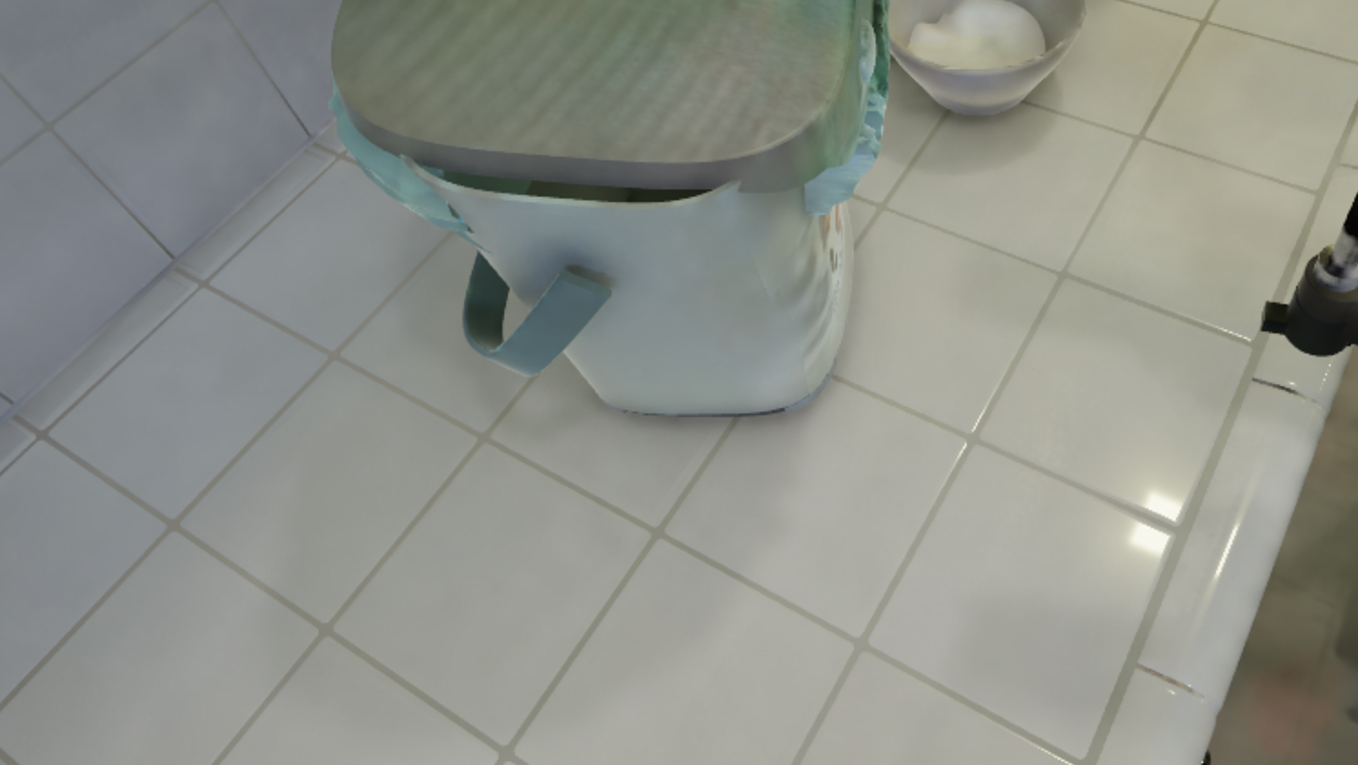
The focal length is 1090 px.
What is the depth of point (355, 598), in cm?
51.1
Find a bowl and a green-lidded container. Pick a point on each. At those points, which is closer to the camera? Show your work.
Bowl: at (991, 19), depth: about 67.7 cm
Green-lidded container: at (587, 20), depth: about 38.3 cm
Compare the depths: 38.3 < 67.7
Closer to the camera: green-lidded container
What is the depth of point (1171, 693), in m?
0.449
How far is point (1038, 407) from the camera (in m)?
0.536
